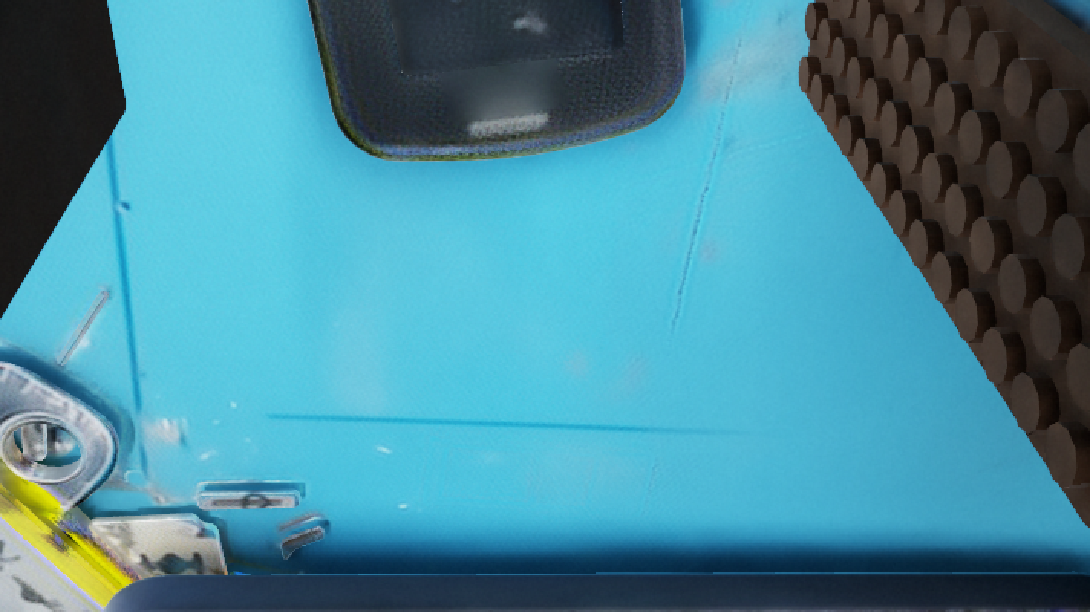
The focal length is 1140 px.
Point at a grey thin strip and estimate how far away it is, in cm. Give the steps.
Position in the image: (268, 499)
Edge pixels: (197, 500), (299, 497)
Span in the image = sqrt((299 - 197)**2 + (500 - 497)**2) = 102 px
Physical span ~ 1.7 cm
Depth = focal length * physical span / span in the image = 1140 * 1.7 / 102 = 19.0 cm
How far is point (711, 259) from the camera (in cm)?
17.0
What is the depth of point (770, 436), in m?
0.19
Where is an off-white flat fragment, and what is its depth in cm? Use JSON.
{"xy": [13, 556], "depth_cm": 18.5}
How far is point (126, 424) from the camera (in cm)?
18.4
